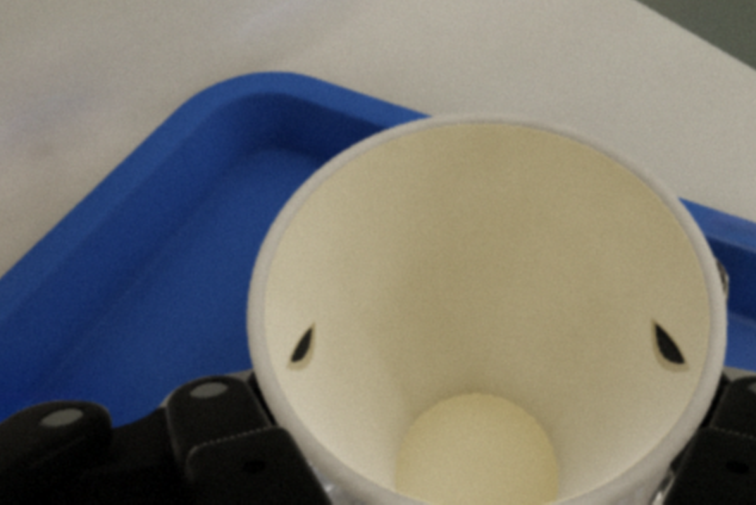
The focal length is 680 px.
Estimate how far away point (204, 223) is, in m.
0.33
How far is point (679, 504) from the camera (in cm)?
6.7
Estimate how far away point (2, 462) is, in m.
0.08
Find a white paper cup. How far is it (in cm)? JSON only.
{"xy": [465, 340], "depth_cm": 18.9}
